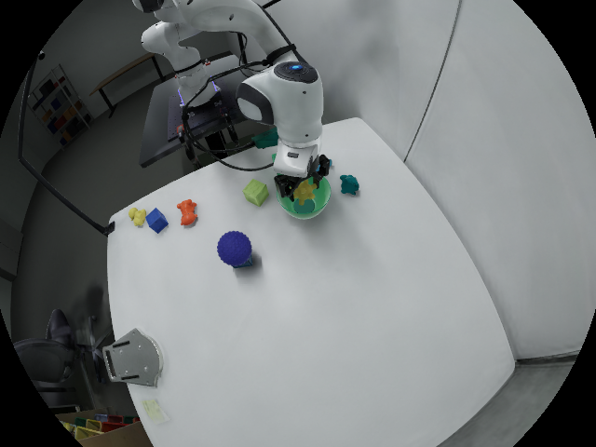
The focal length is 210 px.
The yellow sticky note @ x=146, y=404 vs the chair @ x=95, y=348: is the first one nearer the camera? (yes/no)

Yes

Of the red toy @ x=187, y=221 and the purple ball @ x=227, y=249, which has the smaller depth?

It looks like the purple ball is nearer.

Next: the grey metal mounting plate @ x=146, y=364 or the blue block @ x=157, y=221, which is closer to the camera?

The grey metal mounting plate is in front.

